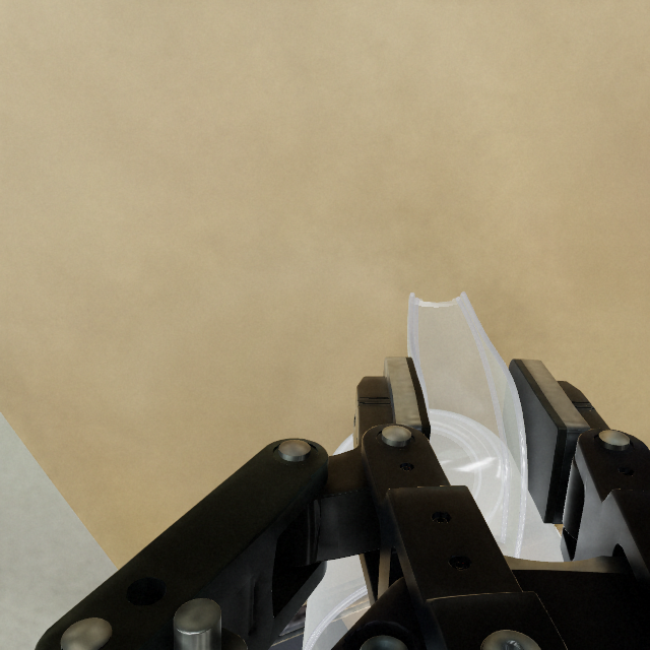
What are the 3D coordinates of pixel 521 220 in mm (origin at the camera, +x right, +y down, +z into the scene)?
(64, -34, 227)

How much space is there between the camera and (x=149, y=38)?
0.205m

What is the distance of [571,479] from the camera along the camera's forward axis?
0.424 ft

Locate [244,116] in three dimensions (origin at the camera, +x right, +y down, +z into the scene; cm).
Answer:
(-2.5, -6.4, 21.3)

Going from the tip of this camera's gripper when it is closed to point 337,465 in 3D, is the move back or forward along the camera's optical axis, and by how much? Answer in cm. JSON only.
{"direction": "back", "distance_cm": 4.5}

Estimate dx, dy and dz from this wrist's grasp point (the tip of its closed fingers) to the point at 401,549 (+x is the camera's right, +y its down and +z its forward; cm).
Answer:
(-2.2, 1.2, -7.9)

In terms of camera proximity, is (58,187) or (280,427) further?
(280,427)

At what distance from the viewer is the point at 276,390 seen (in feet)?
0.815

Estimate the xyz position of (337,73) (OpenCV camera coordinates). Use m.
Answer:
(0.004, -0.075, 0.209)

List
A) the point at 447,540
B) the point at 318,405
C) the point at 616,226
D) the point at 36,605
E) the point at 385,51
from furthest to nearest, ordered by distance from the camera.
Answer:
the point at 36,605 > the point at 318,405 > the point at 616,226 > the point at 385,51 > the point at 447,540

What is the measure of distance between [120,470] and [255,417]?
0.055 meters

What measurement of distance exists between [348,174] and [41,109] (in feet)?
0.313

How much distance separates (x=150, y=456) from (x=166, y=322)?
54 mm

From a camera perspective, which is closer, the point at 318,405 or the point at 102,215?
the point at 102,215

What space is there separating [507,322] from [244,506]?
0.511 feet

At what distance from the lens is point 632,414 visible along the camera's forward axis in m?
0.256

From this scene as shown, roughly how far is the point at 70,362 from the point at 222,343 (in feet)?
0.174

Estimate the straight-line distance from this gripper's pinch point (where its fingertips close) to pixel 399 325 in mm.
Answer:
71

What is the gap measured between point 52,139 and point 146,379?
0.084 metres

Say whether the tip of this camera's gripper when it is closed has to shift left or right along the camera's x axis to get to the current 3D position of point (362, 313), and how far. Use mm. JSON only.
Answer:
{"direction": "left", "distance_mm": 20}

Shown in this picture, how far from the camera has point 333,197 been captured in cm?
22.3

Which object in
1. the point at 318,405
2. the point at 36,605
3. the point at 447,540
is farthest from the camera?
the point at 36,605

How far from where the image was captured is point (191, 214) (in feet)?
0.736

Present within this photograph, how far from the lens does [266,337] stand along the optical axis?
0.790 ft

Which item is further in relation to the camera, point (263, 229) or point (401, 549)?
point (263, 229)

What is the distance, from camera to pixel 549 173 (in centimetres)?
22.1

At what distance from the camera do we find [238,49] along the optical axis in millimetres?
206
